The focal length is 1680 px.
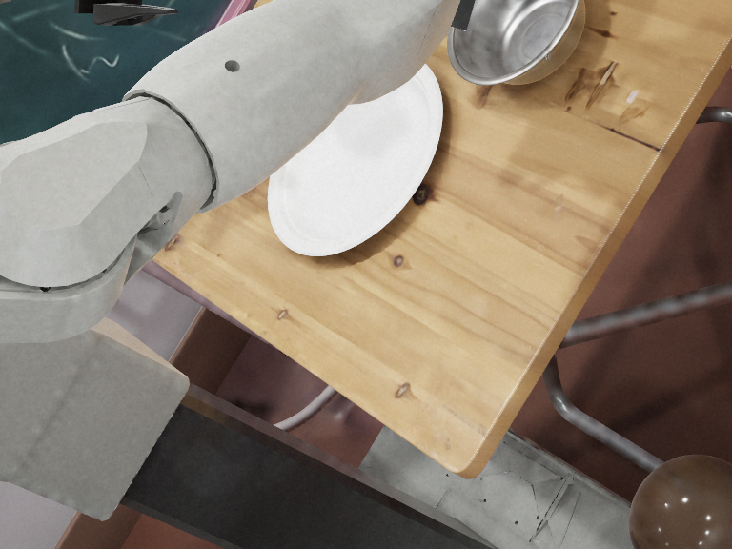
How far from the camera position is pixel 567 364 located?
2.34m

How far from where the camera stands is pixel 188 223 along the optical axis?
6.154 ft

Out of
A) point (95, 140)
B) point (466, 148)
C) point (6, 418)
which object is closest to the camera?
point (95, 140)

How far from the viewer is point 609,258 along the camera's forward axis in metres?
1.46

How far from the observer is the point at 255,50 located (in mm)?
1116

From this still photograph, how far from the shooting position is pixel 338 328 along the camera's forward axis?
1.64 metres

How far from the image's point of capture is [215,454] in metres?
1.64

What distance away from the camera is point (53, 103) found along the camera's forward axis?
2194 mm

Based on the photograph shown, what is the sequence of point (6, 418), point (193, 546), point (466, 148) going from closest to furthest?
1. point (6, 418)
2. point (466, 148)
3. point (193, 546)

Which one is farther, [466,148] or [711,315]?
[711,315]

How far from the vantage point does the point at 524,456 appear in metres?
2.00

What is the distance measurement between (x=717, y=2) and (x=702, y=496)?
43.7 cm

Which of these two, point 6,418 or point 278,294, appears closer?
point 6,418

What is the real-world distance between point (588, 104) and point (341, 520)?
52.5 cm

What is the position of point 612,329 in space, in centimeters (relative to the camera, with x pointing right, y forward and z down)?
(24.0, 163.4, 5.3)

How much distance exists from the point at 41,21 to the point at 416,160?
72.4cm

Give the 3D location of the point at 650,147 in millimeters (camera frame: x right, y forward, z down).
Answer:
(249, 1464, -111)

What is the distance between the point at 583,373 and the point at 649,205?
25.8 centimetres

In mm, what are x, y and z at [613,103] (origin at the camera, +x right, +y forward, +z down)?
(224, 1516, -155)

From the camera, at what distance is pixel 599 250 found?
145.3 cm

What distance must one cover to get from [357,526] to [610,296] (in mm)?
704

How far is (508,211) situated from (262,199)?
35.4 centimetres

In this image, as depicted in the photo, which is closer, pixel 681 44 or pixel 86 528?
pixel 681 44
